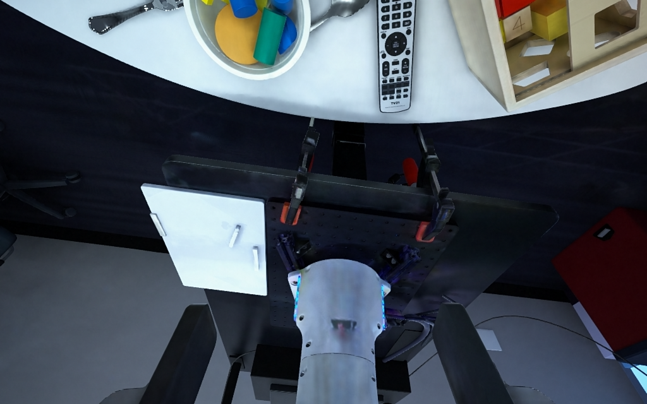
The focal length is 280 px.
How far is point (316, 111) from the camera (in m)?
0.483
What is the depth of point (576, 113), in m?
1.197
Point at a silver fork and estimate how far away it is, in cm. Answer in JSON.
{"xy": [105, 26], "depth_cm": 41.4}
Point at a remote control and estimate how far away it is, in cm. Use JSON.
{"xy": [400, 77], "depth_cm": 41.3}
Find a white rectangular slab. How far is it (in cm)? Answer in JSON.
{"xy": [215, 226], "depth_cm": 47.4}
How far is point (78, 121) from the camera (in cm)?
140.2
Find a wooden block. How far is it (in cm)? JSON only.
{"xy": [515, 23], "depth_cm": 34.3}
